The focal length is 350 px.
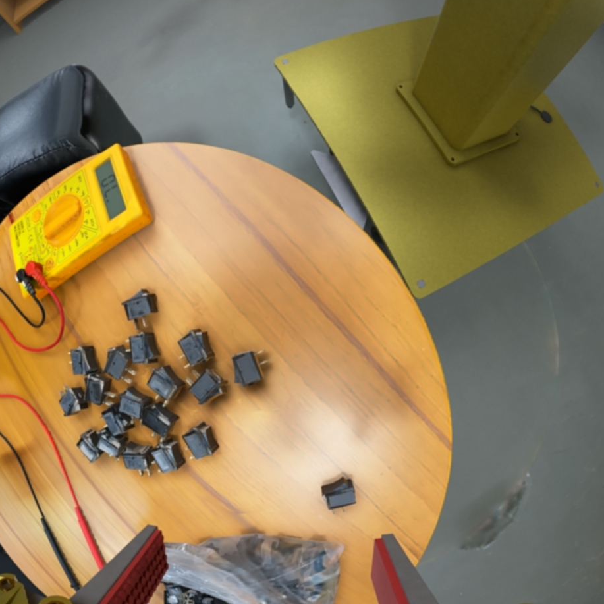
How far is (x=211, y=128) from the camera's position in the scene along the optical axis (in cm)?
83.6

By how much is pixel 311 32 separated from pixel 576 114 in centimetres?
92.6

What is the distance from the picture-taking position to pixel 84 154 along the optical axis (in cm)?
26.1

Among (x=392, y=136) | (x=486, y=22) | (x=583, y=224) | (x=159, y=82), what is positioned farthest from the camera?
(x=159, y=82)

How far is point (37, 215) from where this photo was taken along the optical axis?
0.214 m

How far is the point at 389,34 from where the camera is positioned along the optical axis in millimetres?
536

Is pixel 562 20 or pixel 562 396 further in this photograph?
pixel 562 396

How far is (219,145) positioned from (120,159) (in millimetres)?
690

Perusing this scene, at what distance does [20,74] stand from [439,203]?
1.678 m

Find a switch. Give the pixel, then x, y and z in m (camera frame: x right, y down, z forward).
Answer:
[339, 494], at (0.024, 0.121, 0.198)

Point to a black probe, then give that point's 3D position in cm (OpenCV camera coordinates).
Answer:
[58,554], at (-22.1, 23.2, 20.5)

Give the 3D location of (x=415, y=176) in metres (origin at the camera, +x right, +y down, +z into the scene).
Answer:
(0.179, -0.196, 0.507)

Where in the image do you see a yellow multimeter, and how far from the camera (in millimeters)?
(57, 248), 210 millimeters

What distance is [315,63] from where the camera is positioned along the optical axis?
0.533 m

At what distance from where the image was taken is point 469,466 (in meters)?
0.736

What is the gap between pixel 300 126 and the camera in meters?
0.827

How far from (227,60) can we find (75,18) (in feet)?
2.983

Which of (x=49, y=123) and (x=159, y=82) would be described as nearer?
(x=49, y=123)

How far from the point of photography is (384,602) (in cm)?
8.7

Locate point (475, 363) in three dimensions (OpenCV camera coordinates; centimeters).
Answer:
(41.4, 14.9, 75.9)
